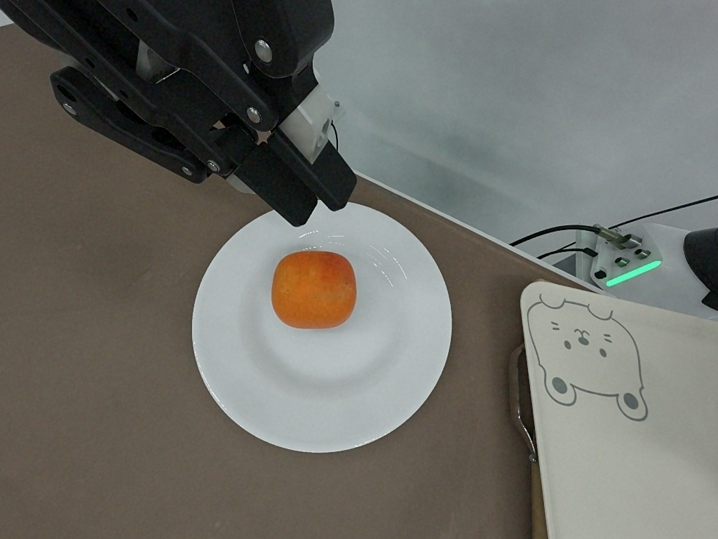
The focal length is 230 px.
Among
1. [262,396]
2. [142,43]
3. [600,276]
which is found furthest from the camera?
[600,276]

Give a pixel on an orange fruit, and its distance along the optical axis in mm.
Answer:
[297,283], 165 mm

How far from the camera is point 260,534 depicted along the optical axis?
164 mm

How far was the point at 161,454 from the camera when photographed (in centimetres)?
17.5

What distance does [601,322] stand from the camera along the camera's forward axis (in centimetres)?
24.6

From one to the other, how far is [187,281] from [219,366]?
0.345 feet

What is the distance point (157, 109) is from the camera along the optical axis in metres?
0.080

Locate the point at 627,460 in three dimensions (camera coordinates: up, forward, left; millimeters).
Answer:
(-159, 194, -223)

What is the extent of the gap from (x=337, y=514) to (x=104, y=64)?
0.271 meters

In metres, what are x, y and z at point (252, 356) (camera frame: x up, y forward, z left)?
(-0.072, 0.194, 0.089)

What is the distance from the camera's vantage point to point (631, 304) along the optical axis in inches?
9.79

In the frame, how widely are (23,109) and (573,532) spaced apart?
72.1cm

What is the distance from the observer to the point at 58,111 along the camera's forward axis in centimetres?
30.6

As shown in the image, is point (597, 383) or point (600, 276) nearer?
point (597, 383)

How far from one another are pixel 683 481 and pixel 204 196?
0.529m

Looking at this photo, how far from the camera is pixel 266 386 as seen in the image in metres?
0.183

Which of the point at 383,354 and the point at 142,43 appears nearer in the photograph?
the point at 142,43

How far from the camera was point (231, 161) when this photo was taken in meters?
0.100
